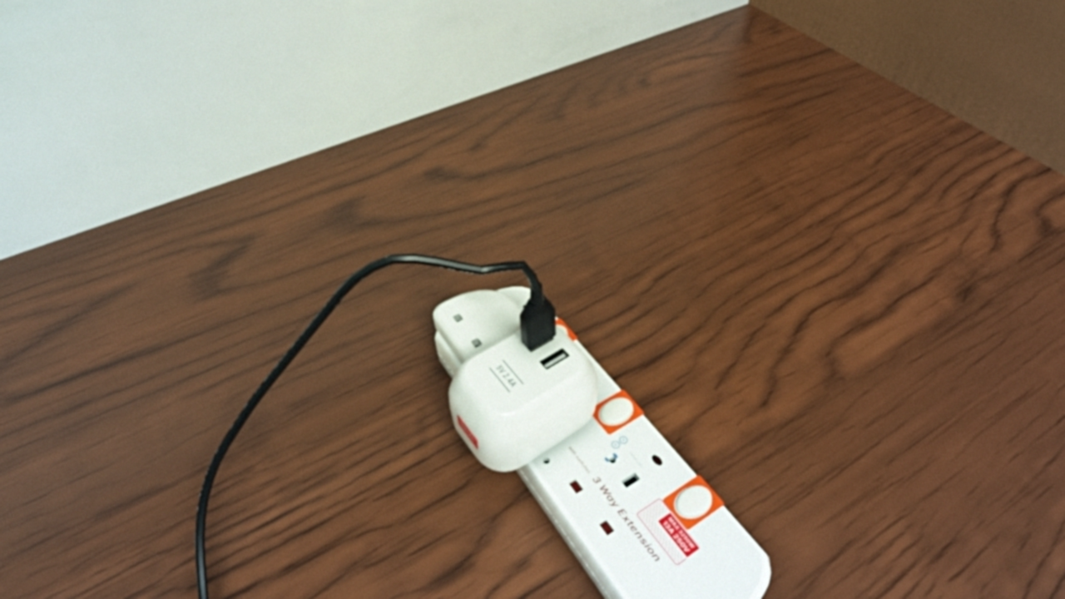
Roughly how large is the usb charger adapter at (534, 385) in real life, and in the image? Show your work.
True size ≈ 6.7 cm
Endpoints: (460, 435), (584, 353)
Size in the image = √((584 − 460)² + (435 − 353)²) = 149 px
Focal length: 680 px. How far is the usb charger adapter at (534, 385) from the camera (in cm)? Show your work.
Distance from the camera = focal length × true size / size in the image = 680 × 6.7 / 149 = 30.6 cm
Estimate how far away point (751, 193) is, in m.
0.47
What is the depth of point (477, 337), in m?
0.34
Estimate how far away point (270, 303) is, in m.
0.41
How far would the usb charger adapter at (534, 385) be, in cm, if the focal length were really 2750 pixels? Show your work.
Distance from the camera = focal length × true size / size in the image = 2750 × 6.7 / 149 = 123.7 cm
